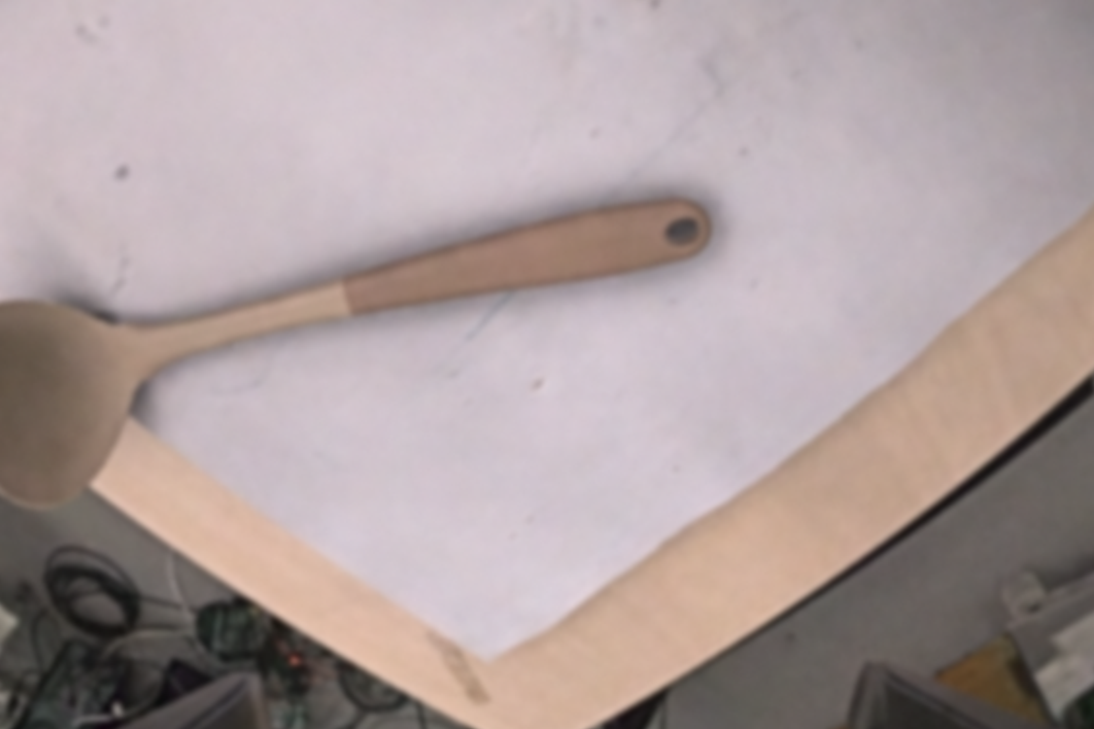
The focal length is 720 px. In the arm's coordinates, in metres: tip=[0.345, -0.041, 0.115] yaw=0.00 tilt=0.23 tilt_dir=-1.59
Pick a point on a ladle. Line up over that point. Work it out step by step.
Ladle: pixel (43, 405)
Where the gripper would land: (549, 294)
Error right in the image ≈ -0.218 m
Error up in the image ≈ -0.037 m
Image right, in the arm's axes = (cos(yaw), sin(yaw)) = (cos(0.00), sin(0.00)) = (1.000, 0.000)
Image up, in the arm's axes = (-sin(yaw), cos(yaw)) = (0.000, 1.000)
Move = error right * image right + error up * image up = -0.218 * (1.000, 0.000) + (-0.037) * (0.000, 1.000) = (-0.218, -0.037) m
Target = tip + move = (0.345, -0.041) + (-0.218, -0.037) = (0.127, -0.078) m
Length of the move = sqrt((-0.218)^2 + (-0.037)^2) = 0.221 m
Lined up before moving (within 0.02 m)? 0.221 >= 0.02, so no
